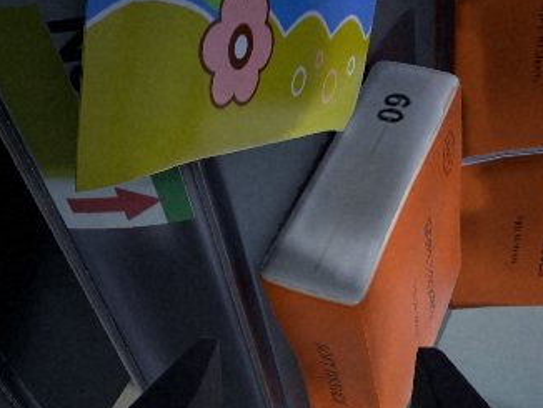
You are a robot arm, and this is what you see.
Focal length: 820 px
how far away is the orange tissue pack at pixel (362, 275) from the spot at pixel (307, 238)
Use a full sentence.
The distance of the spot at pixel (307, 238) from the orange tissue pack at pixel (362, 275) is about 20 mm.
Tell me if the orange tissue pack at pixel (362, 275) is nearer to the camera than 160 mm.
nope
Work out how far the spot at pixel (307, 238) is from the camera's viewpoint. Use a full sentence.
The range from the camera to the spot at pixel (307, 238) is 228 mm.
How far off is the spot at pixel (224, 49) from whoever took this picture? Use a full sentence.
Along the camera's viewing axis, the spot at pixel (224, 49) is 152 mm out.
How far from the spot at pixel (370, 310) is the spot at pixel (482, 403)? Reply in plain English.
Straight-line distance, the spot at pixel (482, 403) to the spot at pixel (370, 310): 131 mm.
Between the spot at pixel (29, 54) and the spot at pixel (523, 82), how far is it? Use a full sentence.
The actual distance between the spot at pixel (523, 82) and the spot at pixel (29, 54) is close to 213 mm.
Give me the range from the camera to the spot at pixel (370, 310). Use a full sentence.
The estimated depth of the spot at pixel (370, 310) from the camera is 222 mm.
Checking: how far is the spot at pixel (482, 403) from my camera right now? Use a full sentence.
Seen from the camera, the spot at pixel (482, 403) lies at a depth of 91 mm.
